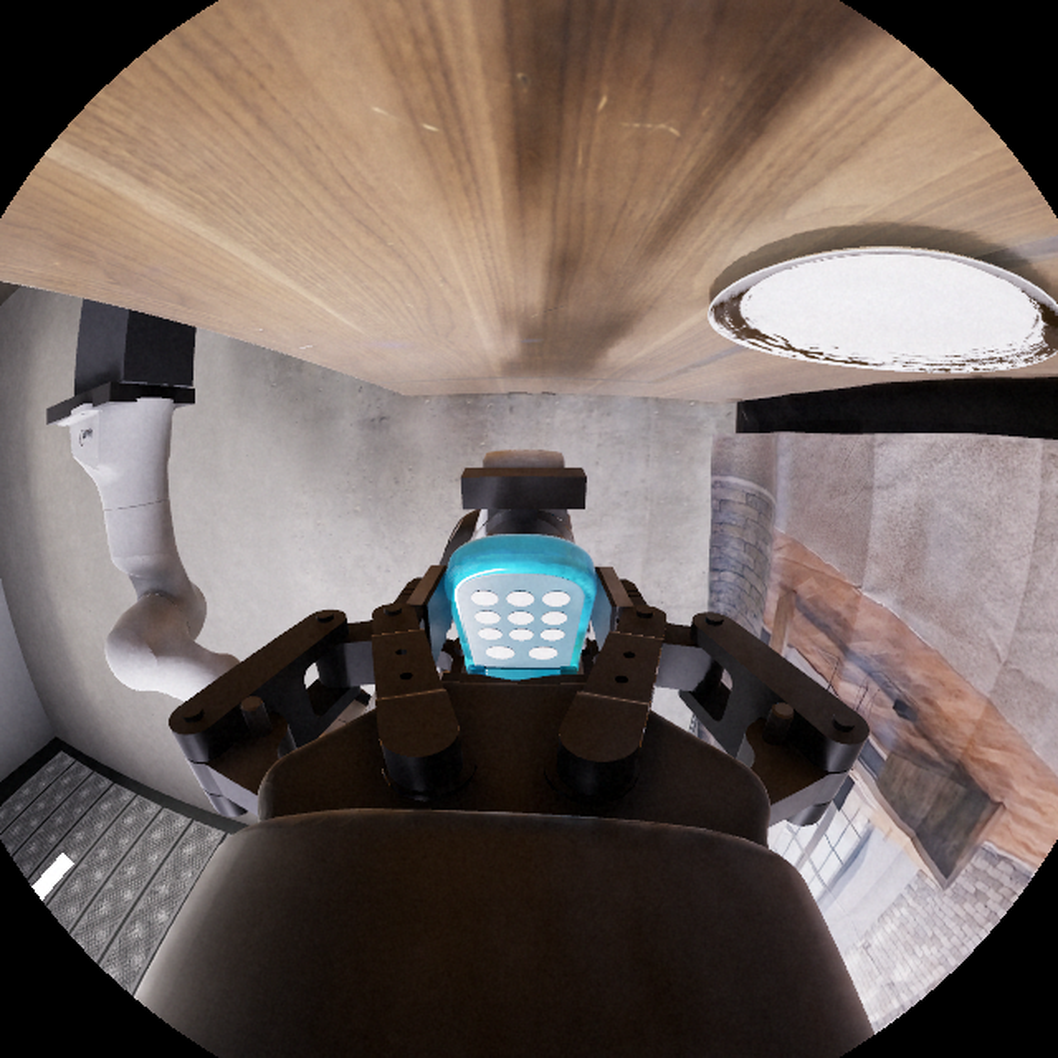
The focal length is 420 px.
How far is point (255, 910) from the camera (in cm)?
1.5
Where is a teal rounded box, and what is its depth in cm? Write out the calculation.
Position in the image: (534, 604)
Endpoints: (449, 606), (593, 606)
Size in pixels = 593 − 449 = 144 px
Actual size ≈ 5.0 cm
Depth = focal length × actual size ÷ size in pixels = 420 × 5.0 ÷ 144 = 14.6 cm
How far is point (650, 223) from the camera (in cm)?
15.3
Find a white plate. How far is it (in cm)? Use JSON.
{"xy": [858, 293], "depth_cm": 16.8}
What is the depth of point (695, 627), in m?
0.102
